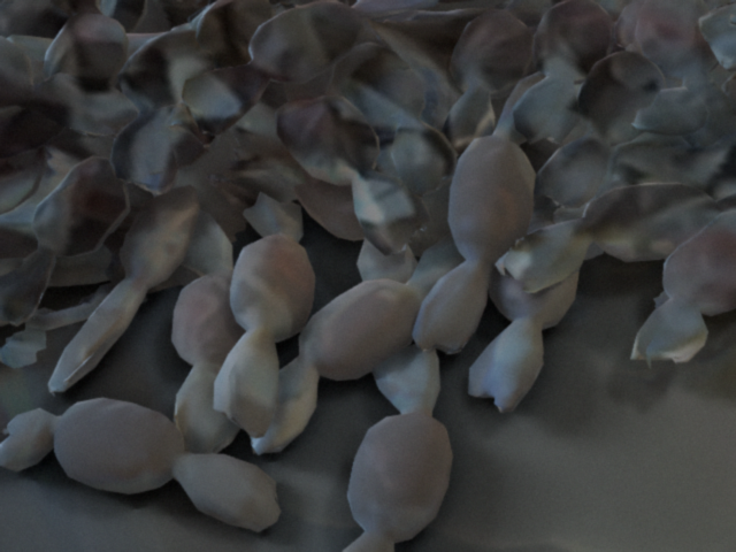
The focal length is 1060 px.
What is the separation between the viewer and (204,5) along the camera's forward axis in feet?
1.06

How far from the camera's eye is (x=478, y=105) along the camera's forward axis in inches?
10.94

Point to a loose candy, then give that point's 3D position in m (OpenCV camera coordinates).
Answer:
(123, 443), at (-0.055, 0.037, 0.237)

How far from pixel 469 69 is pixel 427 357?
82mm

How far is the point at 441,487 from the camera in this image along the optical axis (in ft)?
0.75

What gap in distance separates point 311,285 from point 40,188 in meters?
0.08

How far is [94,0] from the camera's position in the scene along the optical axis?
0.28 m

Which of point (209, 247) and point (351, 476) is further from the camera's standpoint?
point (209, 247)

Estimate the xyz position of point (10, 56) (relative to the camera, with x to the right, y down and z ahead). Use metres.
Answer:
(-0.089, -0.055, 0.264)

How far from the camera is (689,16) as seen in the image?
278 millimetres

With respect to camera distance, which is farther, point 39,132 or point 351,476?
point 39,132

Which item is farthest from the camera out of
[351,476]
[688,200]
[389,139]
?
[389,139]

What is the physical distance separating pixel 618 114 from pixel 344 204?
0.07 metres

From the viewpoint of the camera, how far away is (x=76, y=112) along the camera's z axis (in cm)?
26.5

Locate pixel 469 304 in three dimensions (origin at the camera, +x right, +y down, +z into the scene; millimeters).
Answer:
(24, 7, 253)

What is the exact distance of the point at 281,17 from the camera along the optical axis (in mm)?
272

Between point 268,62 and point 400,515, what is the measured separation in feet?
0.40

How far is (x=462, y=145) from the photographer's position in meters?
0.27
